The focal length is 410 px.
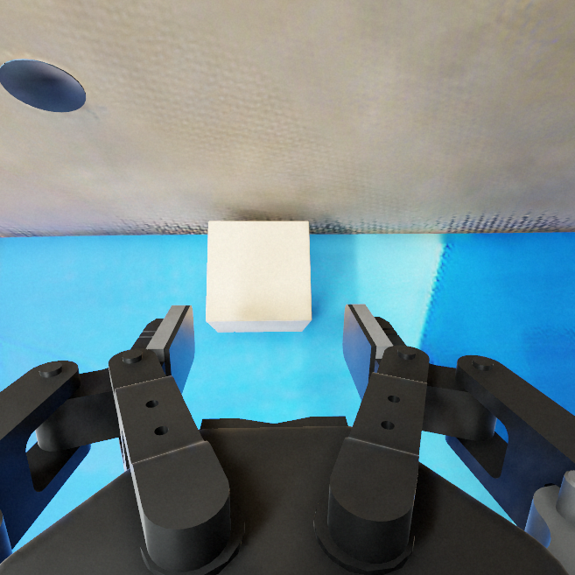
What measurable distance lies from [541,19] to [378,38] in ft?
0.136

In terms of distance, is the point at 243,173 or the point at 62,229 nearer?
the point at 243,173

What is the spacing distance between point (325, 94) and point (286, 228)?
7.6cm

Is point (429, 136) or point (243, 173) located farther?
point (243, 173)

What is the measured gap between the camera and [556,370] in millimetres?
240

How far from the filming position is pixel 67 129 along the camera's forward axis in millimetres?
145

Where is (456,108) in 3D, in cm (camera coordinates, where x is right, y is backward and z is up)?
(5.8, -14.1, 6.1)

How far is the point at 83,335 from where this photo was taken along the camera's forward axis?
0.756 ft

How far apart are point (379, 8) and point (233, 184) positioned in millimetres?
100

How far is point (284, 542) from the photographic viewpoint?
0.061 m

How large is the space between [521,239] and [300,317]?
160mm

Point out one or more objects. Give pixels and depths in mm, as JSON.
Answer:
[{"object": "wooden block", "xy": [273, 286], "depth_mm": 193}]

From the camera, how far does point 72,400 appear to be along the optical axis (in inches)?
3.95

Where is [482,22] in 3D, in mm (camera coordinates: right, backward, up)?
(51, -107, 69)

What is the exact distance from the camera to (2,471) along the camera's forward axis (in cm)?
8.0

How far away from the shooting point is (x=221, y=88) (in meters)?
0.128

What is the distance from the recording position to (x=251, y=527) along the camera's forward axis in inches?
2.49
